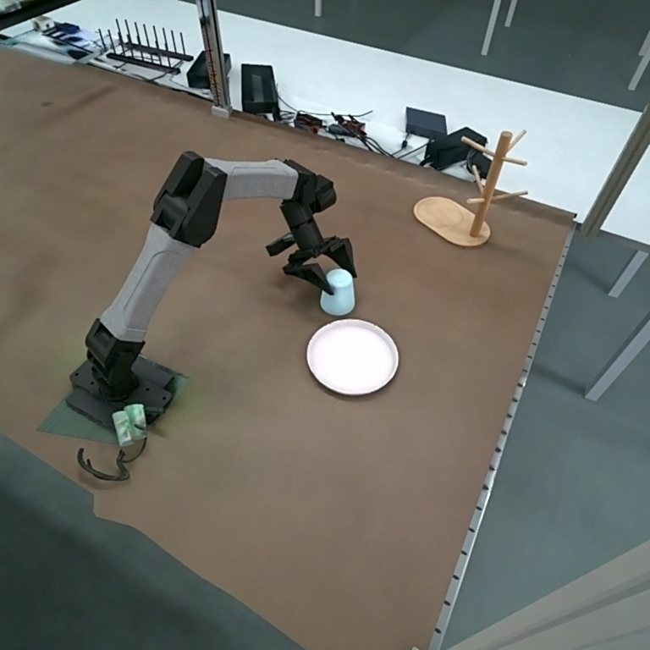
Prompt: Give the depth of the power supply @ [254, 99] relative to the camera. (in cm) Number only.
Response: 161.6

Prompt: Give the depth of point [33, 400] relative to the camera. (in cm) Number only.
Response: 91.0

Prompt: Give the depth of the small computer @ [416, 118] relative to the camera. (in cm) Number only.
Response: 159.4

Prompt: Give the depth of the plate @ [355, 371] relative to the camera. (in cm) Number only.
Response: 96.4

